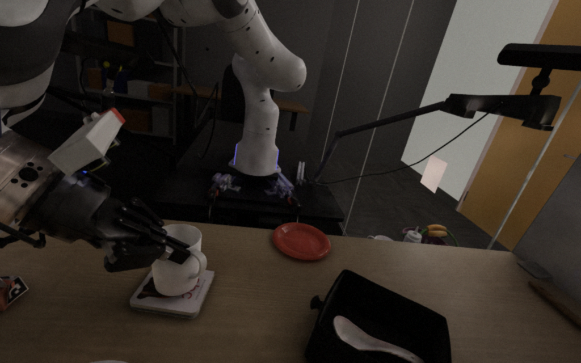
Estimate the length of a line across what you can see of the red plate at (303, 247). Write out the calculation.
Physical span ≈ 13.3 cm
Edge pixels: (273, 234), (330, 248)
Span in the image = sqrt((330 - 273)^2 + (248 - 234)^2) = 59 px
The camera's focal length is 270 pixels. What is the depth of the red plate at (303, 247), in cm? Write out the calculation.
Distance from the camera = focal length * physical span / span in the image = 270 * 13.3 / 59 = 60.9 cm
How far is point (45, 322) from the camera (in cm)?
35.8
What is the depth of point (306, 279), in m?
0.516
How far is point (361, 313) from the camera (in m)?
0.463
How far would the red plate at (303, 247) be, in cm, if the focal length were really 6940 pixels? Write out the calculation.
Distance from the camera = focal length * physical span / span in the image = 6940 * 13.3 / 59 = 1564.4 cm
